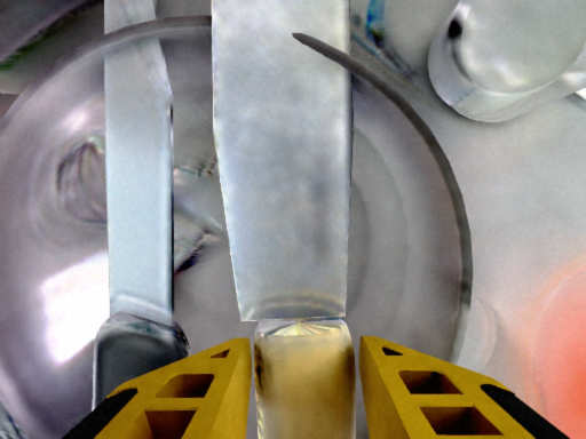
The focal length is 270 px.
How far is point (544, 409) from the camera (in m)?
0.177
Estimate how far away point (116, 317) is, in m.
0.094
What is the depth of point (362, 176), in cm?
14.2
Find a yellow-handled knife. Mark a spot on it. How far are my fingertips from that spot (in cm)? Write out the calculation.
Where the fingertips would meet: at (305, 346), depth ~ 8.9 cm
Yellow-handled knife: at (278, 237), depth ~ 8.8 cm
Forward = object depth - fingertip depth = 8.8 - 8.9 = -0.1 cm
Right of the fingertips ~ -0.9 cm
Down from the fingertips ~ -3.6 cm
Total distance = sqrt(forward**2 + right**2 + down**2) = sqrt((-0.1)**2 + (-0.9)**2 + (-3.6)**2) = 3.7 cm
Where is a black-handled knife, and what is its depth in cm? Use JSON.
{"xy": [147, 269], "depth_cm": 9.7}
